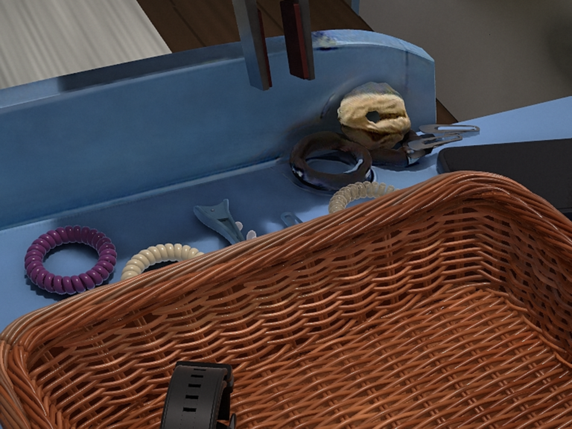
Question: Looking at this photo, what's the depth of the blue hair clip at 224,220? Tell me briefly.
Answer: The blue hair clip at 224,220 sits about 62.0 cm away.

Question: I need to know: is the black smartwatch at 195,395 over 90 cm from the camera?
Answer: No

Question: Which is nearer in depth, the spot at 289,317 or the brown hair tie at 316,141? Tell me briefly.
Answer: It's the spot at 289,317.

